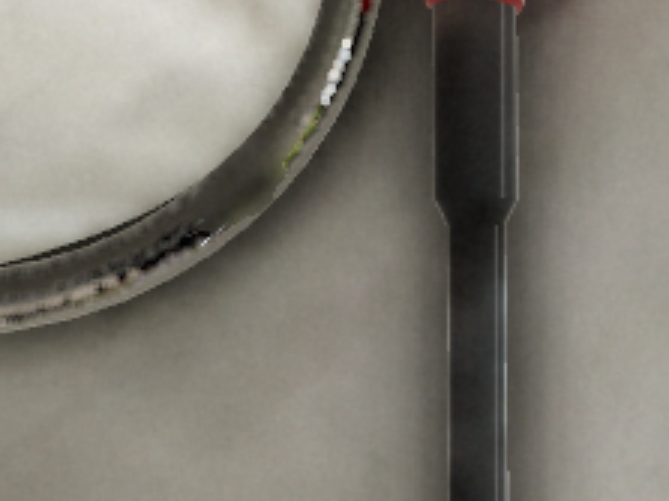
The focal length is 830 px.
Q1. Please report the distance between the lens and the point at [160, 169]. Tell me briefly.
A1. Maybe 5.0 inches.

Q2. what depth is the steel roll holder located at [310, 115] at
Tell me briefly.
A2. Estimated at 5.6 inches.

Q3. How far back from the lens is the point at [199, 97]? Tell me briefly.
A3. Approximately 4.6 inches.

